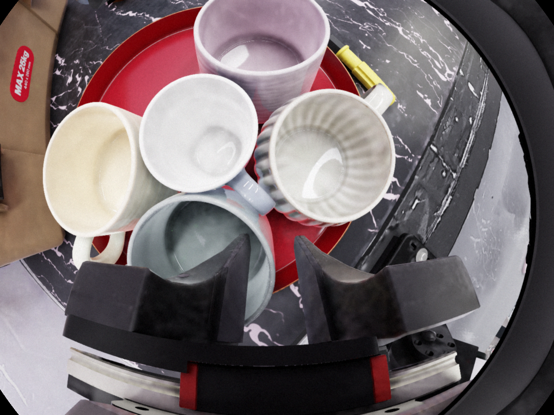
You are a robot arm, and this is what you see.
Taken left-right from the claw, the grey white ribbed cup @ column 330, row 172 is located 5.5 cm to the right.
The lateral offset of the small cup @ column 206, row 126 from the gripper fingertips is 5.6 cm to the left.
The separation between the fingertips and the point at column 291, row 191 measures 6.9 cm.
